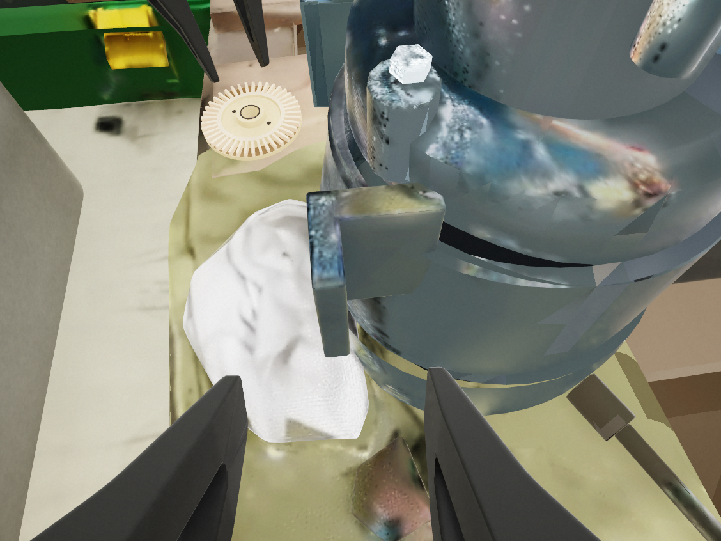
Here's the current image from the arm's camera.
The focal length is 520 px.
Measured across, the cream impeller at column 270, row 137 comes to 60mm.
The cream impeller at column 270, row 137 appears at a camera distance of 301mm.
